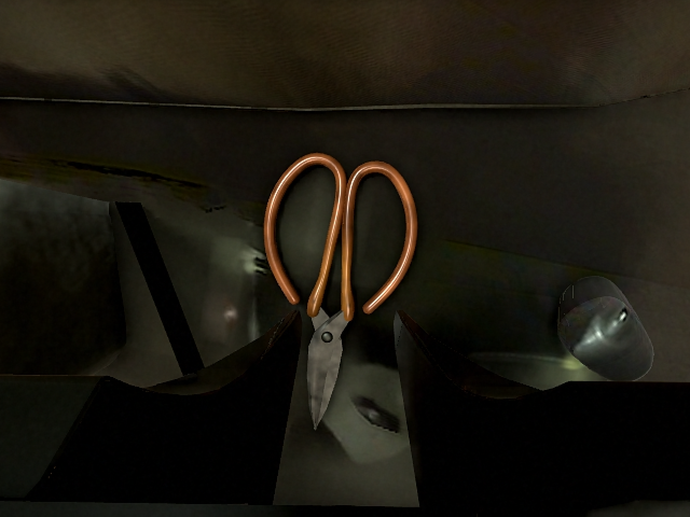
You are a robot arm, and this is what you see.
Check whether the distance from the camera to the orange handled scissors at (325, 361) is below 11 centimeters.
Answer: no
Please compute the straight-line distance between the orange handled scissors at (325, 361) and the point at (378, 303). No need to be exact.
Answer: around 6 centimeters
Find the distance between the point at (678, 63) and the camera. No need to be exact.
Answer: around 18 centimeters
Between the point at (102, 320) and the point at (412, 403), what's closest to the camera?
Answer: the point at (412, 403)
